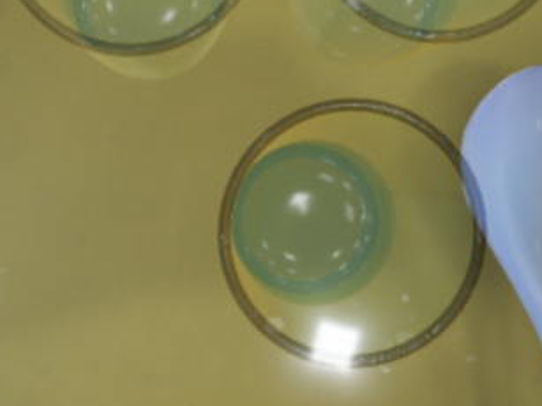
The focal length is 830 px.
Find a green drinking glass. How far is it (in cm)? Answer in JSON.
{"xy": [318, 249], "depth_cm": 22.0}
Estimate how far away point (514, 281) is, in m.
0.216
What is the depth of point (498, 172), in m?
0.226
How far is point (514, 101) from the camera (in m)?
0.224
